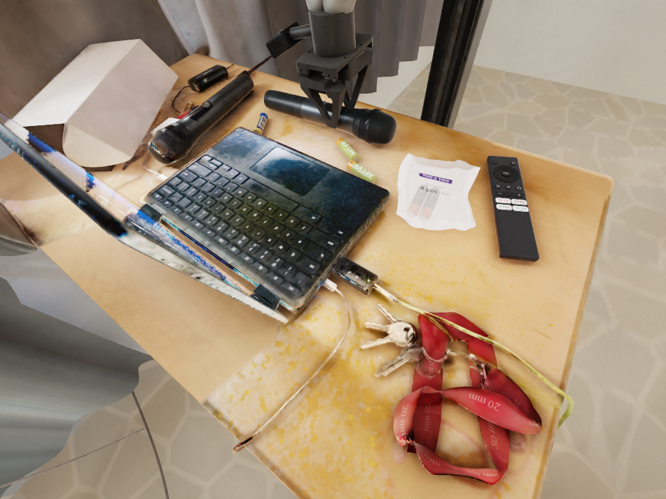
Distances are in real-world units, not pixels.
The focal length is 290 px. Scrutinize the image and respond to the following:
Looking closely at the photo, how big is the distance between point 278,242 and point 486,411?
26.7 centimetres

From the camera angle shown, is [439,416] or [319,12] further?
[319,12]

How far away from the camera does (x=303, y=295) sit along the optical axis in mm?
310

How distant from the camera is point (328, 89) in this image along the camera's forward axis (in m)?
0.39

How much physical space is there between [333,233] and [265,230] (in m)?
0.09

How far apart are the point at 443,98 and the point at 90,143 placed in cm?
93.6

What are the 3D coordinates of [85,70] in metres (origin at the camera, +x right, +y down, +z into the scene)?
(-0.415, -0.300, 0.480)

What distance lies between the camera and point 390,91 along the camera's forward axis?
185.1 centimetres

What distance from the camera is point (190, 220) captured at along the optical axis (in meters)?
0.38

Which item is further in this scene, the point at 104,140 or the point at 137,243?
the point at 104,140

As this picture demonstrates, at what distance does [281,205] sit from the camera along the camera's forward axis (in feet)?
1.26

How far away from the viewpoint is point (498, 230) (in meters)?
0.34

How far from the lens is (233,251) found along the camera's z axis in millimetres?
348

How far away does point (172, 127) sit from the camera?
446 millimetres

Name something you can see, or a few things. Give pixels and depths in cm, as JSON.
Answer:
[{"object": "red lanyard", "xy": [420, 411], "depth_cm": 25.4}, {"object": "black remote control", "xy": [510, 203], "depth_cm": 36.2}, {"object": "black microphone", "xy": [352, 122], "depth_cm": 44.1}, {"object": "black laptop", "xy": [276, 215], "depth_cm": 37.5}, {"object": "white plastic bag", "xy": [441, 200], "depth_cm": 36.4}, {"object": "white cardboard box", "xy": [95, 112], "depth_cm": 42.9}]

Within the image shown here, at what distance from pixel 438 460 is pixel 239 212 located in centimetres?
33.8

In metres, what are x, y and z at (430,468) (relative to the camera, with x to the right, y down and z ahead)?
(0.074, 0.166, 0.217)

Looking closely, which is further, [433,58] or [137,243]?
[433,58]
